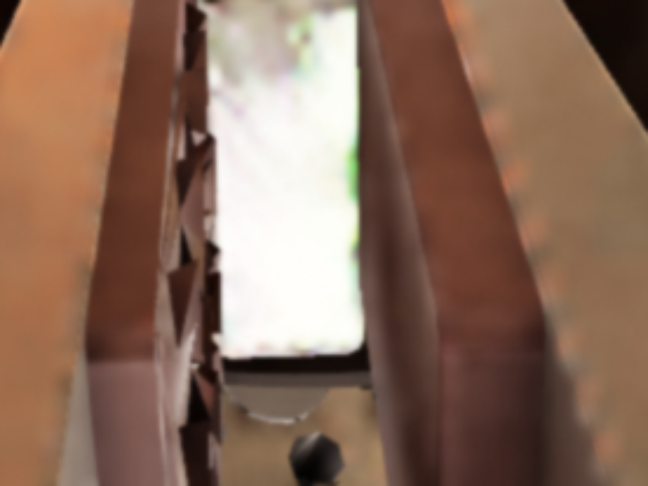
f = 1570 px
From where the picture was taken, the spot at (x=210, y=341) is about six centimetres away.
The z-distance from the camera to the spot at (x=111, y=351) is four centimetres.
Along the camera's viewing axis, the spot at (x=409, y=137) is five centimetres out.
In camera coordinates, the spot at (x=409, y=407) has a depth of six centimetres.
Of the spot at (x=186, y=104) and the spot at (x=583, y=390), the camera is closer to the spot at (x=583, y=390).
